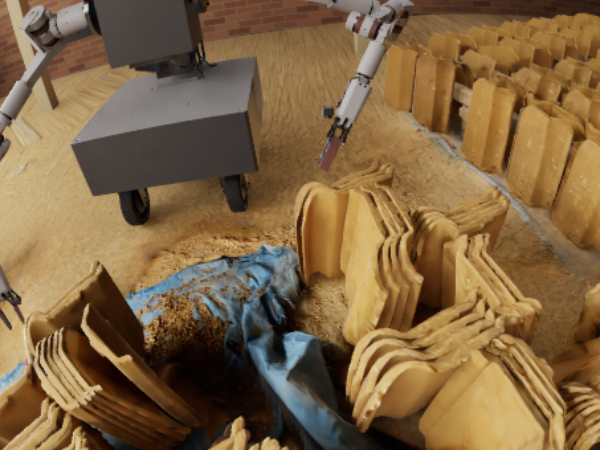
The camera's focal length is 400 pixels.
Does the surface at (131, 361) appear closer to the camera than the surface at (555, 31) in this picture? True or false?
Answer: True.
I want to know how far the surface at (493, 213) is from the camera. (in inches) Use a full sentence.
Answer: In camera coordinates, the surface at (493, 213) has a depth of 29.0 in.
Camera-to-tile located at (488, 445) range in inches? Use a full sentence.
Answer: Relative to the camera, the tile located at (488, 445) sits at a depth of 19.3 in.
